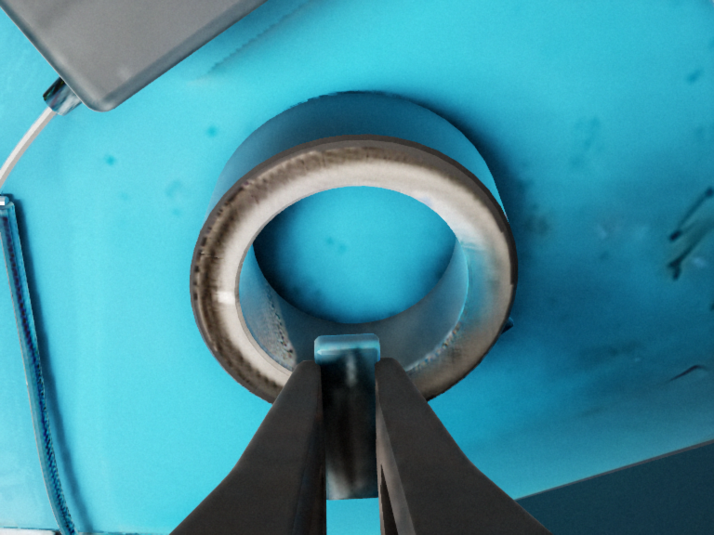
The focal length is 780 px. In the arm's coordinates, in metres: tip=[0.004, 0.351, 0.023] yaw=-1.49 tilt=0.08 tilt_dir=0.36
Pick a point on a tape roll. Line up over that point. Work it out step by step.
Tape roll: pixel (247, 191)
Going straight down, the gripper lands at: (348, 281)
Gap right in the picture ≈ -0.014 m
Gap up in the picture ≈ 0.028 m
Picture right, in the arm's axes = (cos(yaw), sin(yaw)) = (cos(-1.49), sin(-1.49)) = (0.081, -0.997)
Picture up, in the arm's axes = (-sin(yaw), cos(yaw)) = (0.997, 0.081)
Move = gap right · picture right + gap up · picture up = -0.014 · (0.081, -0.997) + 0.028 · (0.997, 0.081) = (0.027, 0.016) m
Target = tip + move = (0.004, 0.351) + (0.027, 0.016) = (0.031, 0.367) m
Distance to move = √(0.027² + 0.016²) = 0.031 m
Lined up to begin with (within 0.02 m)? 0.031 ≥ 0.02, so no
